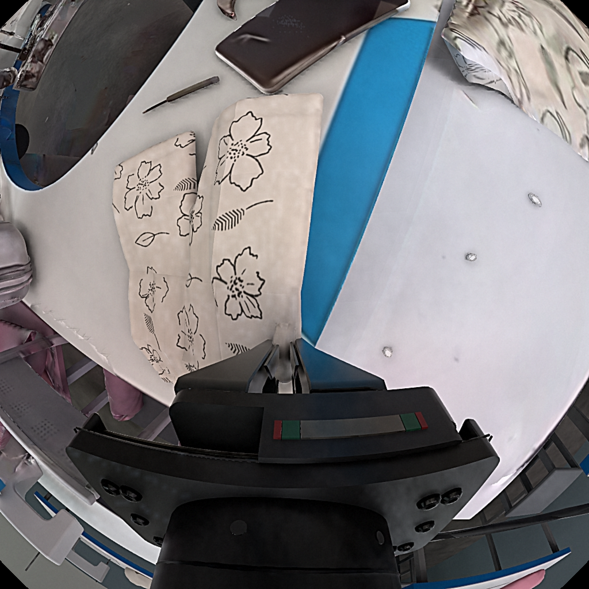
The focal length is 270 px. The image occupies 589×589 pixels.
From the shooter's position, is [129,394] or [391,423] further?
[129,394]

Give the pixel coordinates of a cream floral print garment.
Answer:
(256,198)

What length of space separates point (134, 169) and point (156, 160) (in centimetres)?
2.4

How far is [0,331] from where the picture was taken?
0.398 meters

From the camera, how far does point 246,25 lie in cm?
14.5

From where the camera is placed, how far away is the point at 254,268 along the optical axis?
0.133 meters

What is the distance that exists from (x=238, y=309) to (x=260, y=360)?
55 millimetres

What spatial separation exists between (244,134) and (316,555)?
17.4 cm

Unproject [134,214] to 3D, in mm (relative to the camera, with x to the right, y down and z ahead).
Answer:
(-132, -67, 194)

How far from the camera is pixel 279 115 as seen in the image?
13.0cm

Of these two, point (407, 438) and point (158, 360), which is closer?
point (407, 438)

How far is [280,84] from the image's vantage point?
16.2 centimetres

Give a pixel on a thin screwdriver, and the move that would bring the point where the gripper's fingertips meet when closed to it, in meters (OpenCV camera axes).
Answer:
[169, 99], offset (-0.103, -0.197, 0.031)

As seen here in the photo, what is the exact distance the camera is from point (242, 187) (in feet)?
0.451

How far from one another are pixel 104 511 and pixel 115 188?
91.8cm

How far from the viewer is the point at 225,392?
6.3cm

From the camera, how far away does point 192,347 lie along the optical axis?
0.599ft

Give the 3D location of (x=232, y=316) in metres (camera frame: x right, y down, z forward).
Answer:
(-0.033, 0.011, 0.142)

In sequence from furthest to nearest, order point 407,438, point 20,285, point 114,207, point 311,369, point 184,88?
point 20,285 → point 114,207 → point 184,88 → point 311,369 → point 407,438
